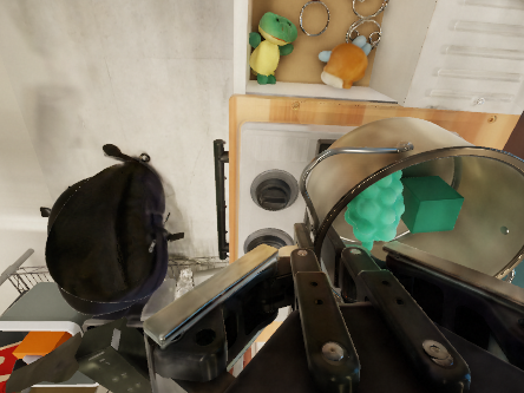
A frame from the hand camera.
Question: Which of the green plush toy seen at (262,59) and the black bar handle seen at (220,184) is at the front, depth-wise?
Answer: the green plush toy

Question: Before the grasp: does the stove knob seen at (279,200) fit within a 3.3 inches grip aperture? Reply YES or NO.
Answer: YES

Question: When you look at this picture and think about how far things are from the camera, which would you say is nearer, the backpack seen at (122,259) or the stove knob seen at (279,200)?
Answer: the stove knob

